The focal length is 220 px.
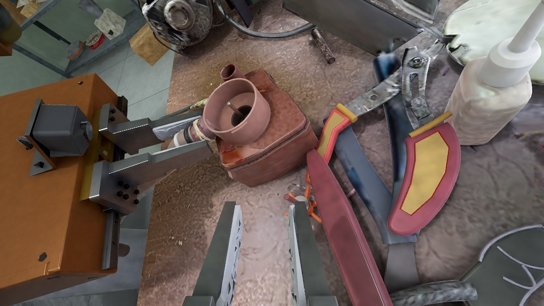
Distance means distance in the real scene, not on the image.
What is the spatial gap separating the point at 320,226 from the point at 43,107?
0.632 ft

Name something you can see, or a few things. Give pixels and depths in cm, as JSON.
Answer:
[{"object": "brown water pump", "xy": [253, 149], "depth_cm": 15.9}, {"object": "pliers", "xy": [443, 147], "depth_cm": 13.3}, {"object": "paint brush", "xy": [359, 277], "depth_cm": 12.1}]

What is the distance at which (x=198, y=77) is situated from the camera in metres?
0.31

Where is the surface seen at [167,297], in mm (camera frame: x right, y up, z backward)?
(-94, -130, -203)

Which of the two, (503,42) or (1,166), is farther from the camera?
(1,166)

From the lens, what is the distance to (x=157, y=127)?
17.3 cm

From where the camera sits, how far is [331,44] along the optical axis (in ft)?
0.77

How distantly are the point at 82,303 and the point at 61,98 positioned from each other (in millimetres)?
1759

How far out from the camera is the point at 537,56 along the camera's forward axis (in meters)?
0.10

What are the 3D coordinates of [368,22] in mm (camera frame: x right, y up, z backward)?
(75, 101, -174)

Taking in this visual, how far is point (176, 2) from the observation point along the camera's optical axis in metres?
0.26

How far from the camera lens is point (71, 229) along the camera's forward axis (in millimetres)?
128

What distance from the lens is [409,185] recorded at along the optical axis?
0.438 ft

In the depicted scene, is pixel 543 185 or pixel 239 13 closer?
pixel 543 185

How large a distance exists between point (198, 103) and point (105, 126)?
115 millimetres

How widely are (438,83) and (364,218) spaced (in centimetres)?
12.0

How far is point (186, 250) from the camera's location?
8.39 inches

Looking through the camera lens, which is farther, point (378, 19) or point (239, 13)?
point (239, 13)
